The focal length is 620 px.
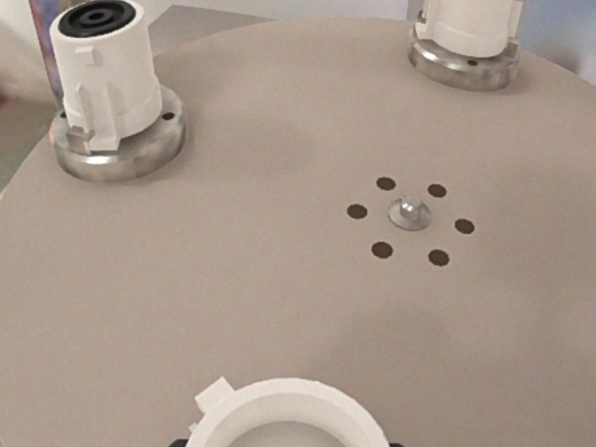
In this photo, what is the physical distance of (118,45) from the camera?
0.662ft

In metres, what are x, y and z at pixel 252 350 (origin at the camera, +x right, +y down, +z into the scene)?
(-0.013, 0.037, 0.179)

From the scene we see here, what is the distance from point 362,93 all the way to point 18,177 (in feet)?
0.49

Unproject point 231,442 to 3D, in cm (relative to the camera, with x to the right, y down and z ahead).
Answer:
(-1.2, 4.1, 11.1)

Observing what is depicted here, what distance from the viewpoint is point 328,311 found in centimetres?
19.0

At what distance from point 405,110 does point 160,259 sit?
0.420 ft

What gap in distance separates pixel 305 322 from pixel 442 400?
0.05 meters

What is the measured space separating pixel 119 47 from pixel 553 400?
0.590 feet

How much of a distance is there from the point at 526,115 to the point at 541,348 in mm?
127

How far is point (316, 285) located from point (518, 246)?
0.07m

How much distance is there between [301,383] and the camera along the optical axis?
10.0 cm

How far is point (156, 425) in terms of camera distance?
160 mm

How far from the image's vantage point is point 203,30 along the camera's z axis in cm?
56.7

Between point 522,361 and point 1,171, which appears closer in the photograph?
point 522,361

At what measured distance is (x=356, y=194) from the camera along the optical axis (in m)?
0.23

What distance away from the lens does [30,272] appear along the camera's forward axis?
0.20 m

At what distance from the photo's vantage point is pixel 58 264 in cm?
20.0

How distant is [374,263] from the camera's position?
0.20m

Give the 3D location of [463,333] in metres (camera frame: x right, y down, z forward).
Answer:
(0.051, 0.033, 0.186)
